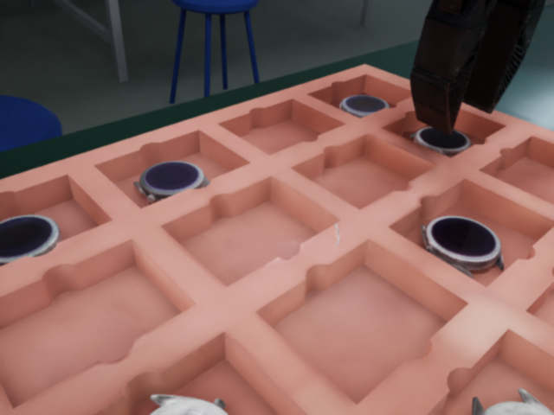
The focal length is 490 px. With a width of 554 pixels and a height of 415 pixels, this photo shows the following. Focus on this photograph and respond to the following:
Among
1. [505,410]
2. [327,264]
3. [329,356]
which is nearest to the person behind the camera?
[505,410]

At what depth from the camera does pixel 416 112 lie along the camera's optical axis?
1.083 ft

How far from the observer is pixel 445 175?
1.043 feet

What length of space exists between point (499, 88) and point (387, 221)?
0.146 metres

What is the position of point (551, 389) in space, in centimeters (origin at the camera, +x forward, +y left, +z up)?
(21.1, -11.8, -7.8)

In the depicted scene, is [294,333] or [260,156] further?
[260,156]

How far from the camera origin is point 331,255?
0.252 metres

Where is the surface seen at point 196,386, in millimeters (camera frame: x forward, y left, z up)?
(208, 34, -76)

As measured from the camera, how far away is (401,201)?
29.3 centimetres

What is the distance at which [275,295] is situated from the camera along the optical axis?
22.8cm

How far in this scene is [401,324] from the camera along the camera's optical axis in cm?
24.0

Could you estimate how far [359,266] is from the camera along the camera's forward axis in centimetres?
27.2

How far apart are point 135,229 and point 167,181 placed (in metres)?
0.060

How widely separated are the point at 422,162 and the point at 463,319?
0.143m

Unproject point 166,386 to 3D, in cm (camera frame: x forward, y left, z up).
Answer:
(20.0, 4.5, -7.3)

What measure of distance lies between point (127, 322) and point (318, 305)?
0.094m

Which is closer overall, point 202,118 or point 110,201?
point 110,201

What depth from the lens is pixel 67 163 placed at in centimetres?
31.5

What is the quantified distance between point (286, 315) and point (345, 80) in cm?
27.5

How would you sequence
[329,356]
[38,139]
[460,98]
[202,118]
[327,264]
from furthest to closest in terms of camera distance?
1. [38,139]
2. [202,118]
3. [460,98]
4. [327,264]
5. [329,356]

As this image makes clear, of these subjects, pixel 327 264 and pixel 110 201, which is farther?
pixel 110 201

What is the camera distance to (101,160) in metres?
0.319

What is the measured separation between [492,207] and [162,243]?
203 millimetres
